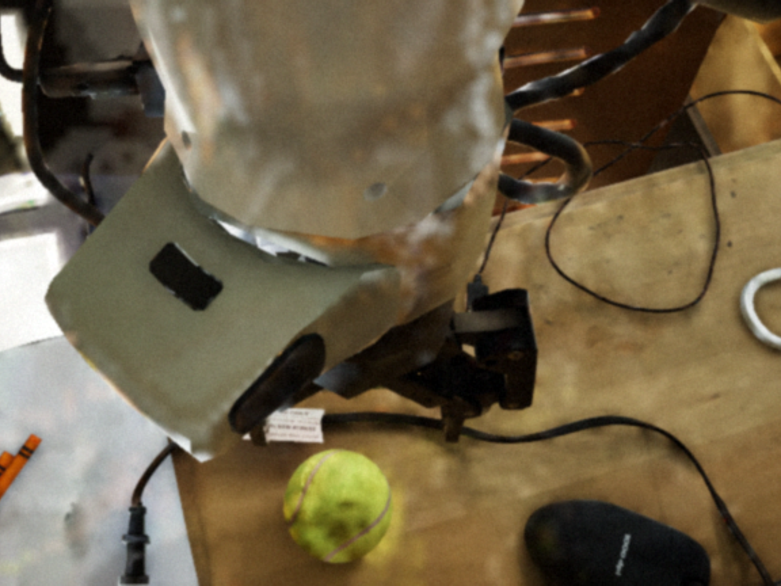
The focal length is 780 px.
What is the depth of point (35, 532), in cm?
47.6
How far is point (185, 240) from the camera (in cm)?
20.0
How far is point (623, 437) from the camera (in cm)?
49.9
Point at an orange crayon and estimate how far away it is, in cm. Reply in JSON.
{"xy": [3, 482], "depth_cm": 47.8}
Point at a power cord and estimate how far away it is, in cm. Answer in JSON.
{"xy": [724, 514], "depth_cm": 47.8}
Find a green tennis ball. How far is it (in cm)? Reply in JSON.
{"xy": [327, 495], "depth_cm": 42.5}
